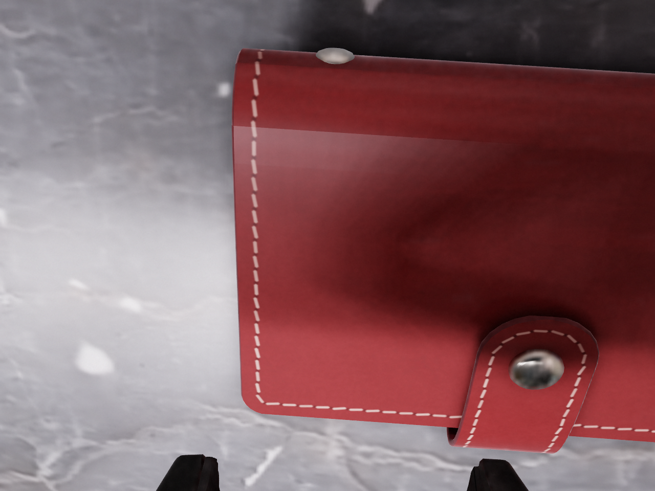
Is the gap between the camera and the red card holder at (455, 265) smaller than 55 millimeters? (yes/no)
No.

How far into the scene is the spot at pixel (428, 3), counting from the camera (millimetres)?
Somewhere near 137 millimeters.

Distance of the spot at pixel (248, 176) from the lens (millimetres)?
Depth: 121 millimeters.

